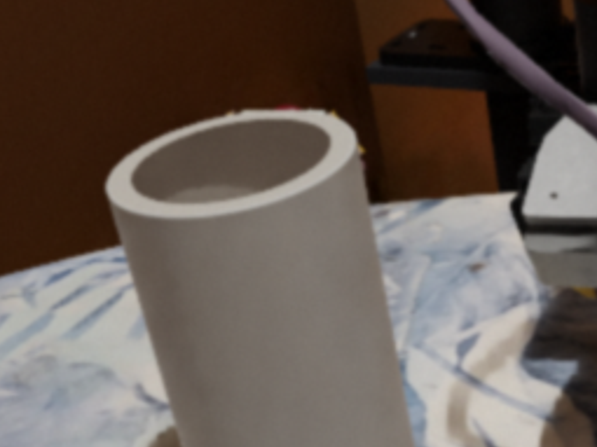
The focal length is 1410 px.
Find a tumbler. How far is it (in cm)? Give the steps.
Pixel: (293, 310)
Opposite edges: (156, 359), (386, 292)
Span in the image = √((386 - 156)² + (359 - 292)²) = 240 px
Physical span ≈ 9.2 cm
Depth = focal length · physical span / span in the image = 1410 · 9.2 / 240 = 54.0 cm
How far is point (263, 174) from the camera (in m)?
0.58
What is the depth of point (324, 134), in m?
0.56
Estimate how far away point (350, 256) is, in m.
0.53
